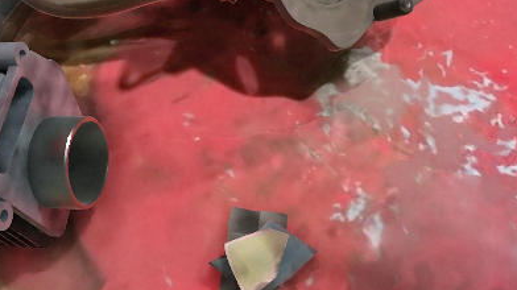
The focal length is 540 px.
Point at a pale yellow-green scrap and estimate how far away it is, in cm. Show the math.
Location: (260, 252)
Opposite edges: (253, 233), (271, 282)
Span in the image = sqrt((271 - 253)^2 + (282 - 233)^2) = 52 px
Physical span: about 3.0 cm
Depth = focal length * physical span / span in the image = 540 * 3.0 / 52 = 31.2 cm
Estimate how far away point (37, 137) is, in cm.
31.0
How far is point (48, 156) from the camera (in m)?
0.305
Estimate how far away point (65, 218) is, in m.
0.348
